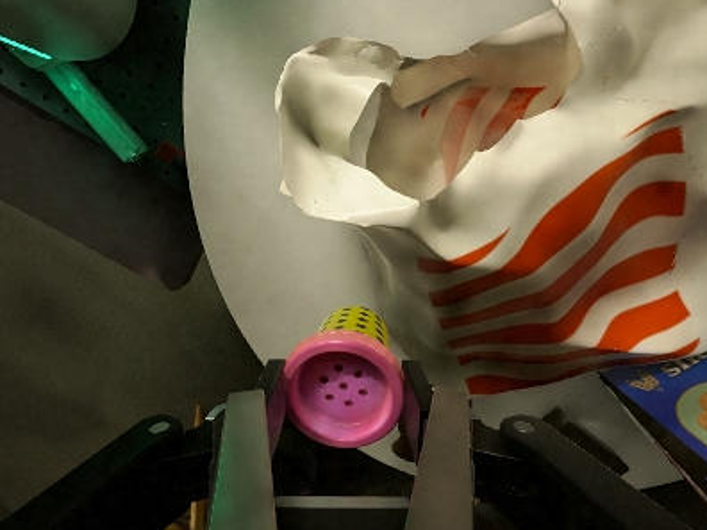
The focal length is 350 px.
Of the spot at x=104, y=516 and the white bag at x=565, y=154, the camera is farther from the white bag at x=565, y=154.
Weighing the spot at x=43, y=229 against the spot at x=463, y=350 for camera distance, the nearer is the spot at x=463, y=350.
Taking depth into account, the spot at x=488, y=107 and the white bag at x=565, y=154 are 126mm apart.
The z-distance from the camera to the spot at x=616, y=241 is 315mm.
